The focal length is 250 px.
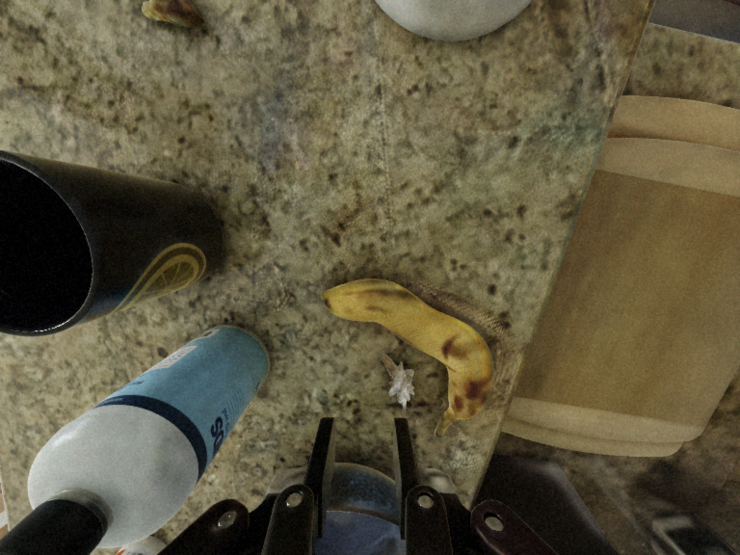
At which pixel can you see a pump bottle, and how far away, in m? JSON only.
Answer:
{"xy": [190, 419], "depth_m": 0.132}

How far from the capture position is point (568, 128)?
7.41 inches

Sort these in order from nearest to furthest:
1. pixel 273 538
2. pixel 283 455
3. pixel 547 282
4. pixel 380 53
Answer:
pixel 273 538, pixel 380 53, pixel 547 282, pixel 283 455

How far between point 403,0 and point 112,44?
20.2cm

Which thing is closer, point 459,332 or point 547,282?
point 459,332

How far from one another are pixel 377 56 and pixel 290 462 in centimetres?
36.3

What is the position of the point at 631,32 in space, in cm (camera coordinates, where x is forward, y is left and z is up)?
(17.5, -18.1, 17.0)

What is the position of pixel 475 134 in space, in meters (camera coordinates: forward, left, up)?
(0.189, -0.079, 0.107)

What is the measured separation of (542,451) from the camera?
390 mm

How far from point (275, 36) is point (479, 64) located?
0.145 meters

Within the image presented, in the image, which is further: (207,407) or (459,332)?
(459,332)

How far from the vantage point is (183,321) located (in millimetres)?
222

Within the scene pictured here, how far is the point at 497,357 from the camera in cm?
23.0

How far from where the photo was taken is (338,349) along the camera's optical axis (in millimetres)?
228

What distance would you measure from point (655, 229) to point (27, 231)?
537 mm

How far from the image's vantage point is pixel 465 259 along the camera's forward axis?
210mm

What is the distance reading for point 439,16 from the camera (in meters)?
0.156

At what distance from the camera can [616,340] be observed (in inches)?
12.33
